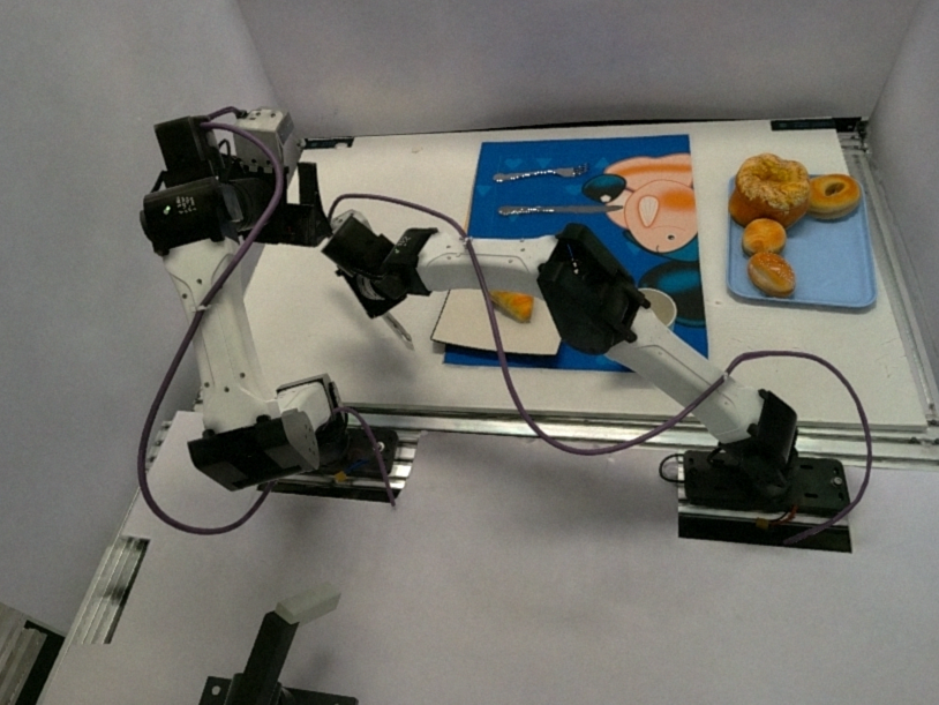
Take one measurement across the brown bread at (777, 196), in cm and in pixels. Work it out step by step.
Actual size ≈ 12.5 cm
Edge pixels: (734, 184), (808, 205)
Apparent size = √((808 - 734)² + (205 - 184)²) = 77 px
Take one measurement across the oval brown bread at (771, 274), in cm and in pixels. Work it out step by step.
Actual size ≈ 8.5 cm
Edge pixels: (753, 256), (791, 294)
Apparent size = √((791 - 753)² + (294 - 256)²) = 54 px
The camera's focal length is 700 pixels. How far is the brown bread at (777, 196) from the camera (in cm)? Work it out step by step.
Distance from the camera = focal length × actual size / apparent size = 700 × 12.5 / 77 = 113.6 cm
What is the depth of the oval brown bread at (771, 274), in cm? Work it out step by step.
Distance from the camera = focal length × actual size / apparent size = 700 × 8.5 / 54 = 110.2 cm
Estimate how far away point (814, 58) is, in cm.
128.6
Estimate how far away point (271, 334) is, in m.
1.255
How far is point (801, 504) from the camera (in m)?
0.892
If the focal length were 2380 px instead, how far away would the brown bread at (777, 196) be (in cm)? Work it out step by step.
Distance from the camera = focal length × actual size / apparent size = 2380 × 12.5 / 77 = 386.4 cm
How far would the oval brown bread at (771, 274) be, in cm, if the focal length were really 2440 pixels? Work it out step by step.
Distance from the camera = focal length × actual size / apparent size = 2440 × 8.5 / 54 = 384.1 cm
